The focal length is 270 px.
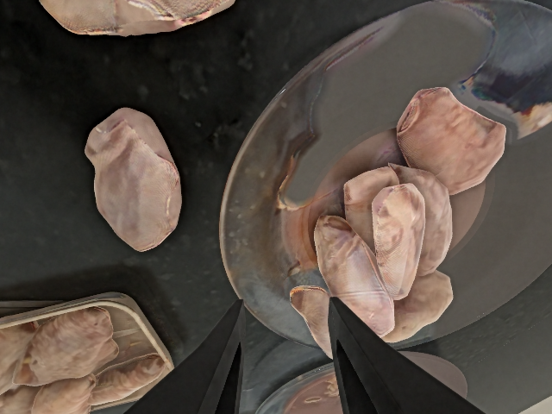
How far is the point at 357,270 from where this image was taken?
0.574 ft

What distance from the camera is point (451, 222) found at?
0.612ft

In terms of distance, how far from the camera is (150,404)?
0.051 m

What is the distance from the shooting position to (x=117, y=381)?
0.665 feet

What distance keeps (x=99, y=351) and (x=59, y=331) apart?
30 mm

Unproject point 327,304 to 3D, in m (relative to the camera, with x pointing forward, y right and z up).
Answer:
(0.183, 0.035, -0.065)

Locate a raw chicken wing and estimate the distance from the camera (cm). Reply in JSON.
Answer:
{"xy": [128, 159], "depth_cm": 13.6}

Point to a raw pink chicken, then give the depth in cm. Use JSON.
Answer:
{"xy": [450, 150], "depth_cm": 15.0}

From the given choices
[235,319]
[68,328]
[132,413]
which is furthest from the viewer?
[68,328]

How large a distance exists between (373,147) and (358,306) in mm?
103

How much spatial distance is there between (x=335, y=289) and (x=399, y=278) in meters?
0.041

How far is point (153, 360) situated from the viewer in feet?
0.688

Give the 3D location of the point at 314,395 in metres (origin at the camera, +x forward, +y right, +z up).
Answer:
(0.281, 0.040, -0.196)

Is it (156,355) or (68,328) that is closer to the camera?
(68,328)

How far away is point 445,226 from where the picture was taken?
0.587ft

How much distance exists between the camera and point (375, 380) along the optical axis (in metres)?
0.060

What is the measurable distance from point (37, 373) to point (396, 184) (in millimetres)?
264

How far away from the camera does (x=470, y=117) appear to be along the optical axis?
14.1cm

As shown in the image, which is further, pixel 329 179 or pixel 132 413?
pixel 329 179
